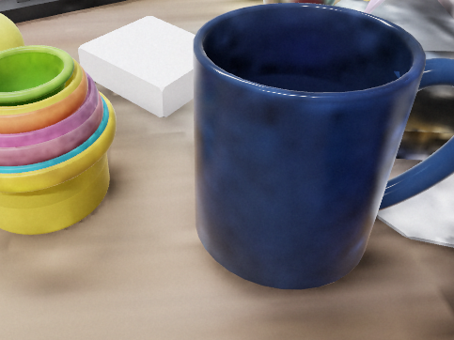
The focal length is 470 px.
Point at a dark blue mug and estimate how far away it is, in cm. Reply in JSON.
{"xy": [312, 74], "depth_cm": 21.8}
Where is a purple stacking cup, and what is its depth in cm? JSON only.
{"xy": [53, 131], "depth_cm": 20.6}
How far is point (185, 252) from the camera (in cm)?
22.3
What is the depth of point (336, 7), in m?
0.198
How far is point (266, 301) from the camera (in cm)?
20.0
